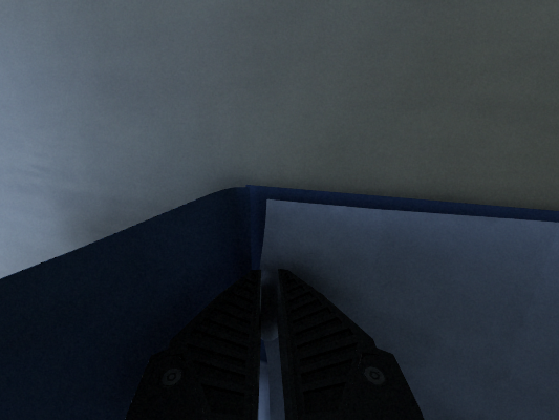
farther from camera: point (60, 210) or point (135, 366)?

Point (60, 210).

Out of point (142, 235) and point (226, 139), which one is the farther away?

Point (226, 139).

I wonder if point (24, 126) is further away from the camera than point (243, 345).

Yes.

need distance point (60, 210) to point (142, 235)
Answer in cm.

15.2 cm.

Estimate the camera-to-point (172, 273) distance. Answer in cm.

8.8 cm.

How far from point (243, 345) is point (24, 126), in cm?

20.3 cm.

